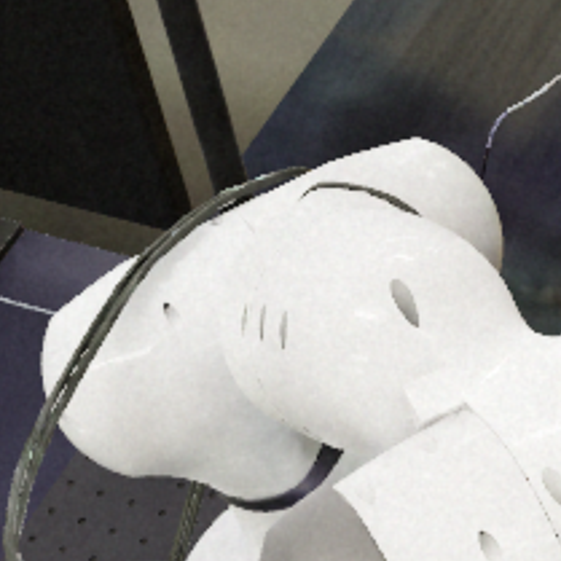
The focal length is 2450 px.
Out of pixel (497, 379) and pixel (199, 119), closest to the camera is pixel (497, 379).
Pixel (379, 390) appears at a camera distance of 1.01 metres.
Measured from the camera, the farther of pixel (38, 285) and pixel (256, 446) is pixel (38, 285).
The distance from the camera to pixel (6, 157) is 1.82 metres.
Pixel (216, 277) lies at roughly 1.25 metres from the camera.
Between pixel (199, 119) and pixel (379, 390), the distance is 0.63 metres.
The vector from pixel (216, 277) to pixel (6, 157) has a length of 0.61 metres.
